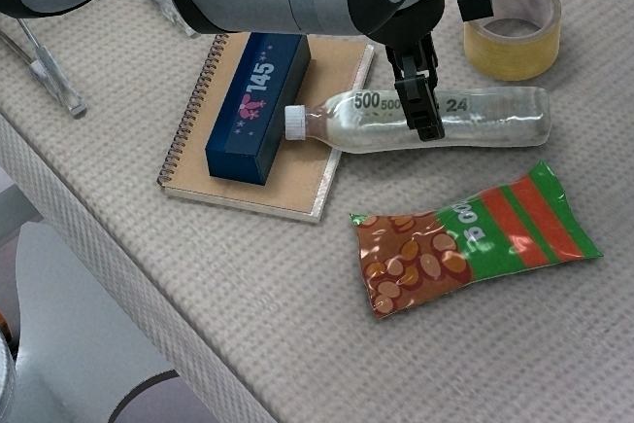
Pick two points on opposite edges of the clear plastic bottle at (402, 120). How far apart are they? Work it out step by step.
Physical span ≈ 21.8 cm
Endpoints: (305, 122), (551, 117)
Apparent span = √((551 - 305)² + (122 - 117)²) = 246 px
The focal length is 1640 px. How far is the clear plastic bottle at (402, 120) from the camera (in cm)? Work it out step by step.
Depth = focal length · physical span / apparent span = 1640 · 21.8 / 246 = 145.3 cm
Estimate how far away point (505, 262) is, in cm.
138.0
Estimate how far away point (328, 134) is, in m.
1.461
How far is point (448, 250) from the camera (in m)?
1.381
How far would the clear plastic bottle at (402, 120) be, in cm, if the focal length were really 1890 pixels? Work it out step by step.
Depth = focal length · physical span / apparent span = 1890 · 21.8 / 246 = 167.5 cm
